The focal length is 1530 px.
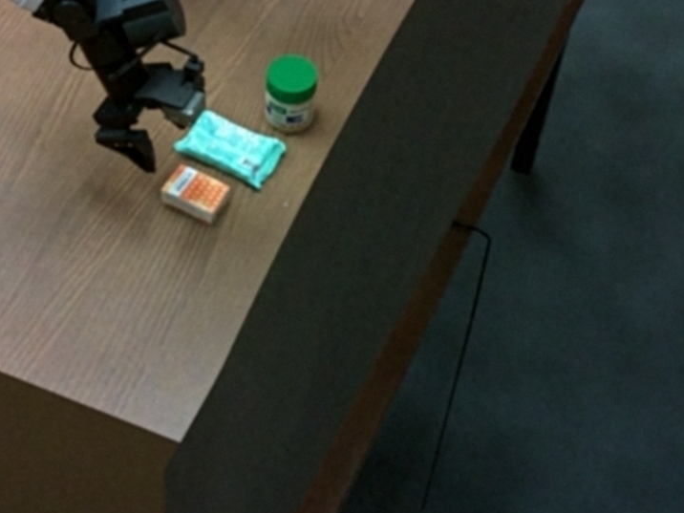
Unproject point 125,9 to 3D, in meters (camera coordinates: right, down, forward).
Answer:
(-0.245, -0.280, 1.729)

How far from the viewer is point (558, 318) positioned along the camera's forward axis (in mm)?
2810

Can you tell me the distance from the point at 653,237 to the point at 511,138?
0.95m

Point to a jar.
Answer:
(294, 118)

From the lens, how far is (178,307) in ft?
6.12

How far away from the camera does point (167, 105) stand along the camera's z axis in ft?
5.83

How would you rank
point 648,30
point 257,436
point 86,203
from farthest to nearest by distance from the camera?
point 648,30
point 86,203
point 257,436

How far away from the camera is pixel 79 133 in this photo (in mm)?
2018

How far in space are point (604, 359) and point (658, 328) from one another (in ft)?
0.43

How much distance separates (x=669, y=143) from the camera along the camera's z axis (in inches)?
121.68

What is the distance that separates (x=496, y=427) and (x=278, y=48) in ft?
2.83

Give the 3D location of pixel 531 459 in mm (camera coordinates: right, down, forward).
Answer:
(324, 346, 2629)

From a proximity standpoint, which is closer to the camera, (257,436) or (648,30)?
(257,436)

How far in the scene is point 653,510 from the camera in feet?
8.49

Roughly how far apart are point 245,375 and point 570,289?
6.327ft

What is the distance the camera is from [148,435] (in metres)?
0.87

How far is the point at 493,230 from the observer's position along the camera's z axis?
9.586 ft

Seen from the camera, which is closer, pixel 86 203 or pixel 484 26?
pixel 484 26
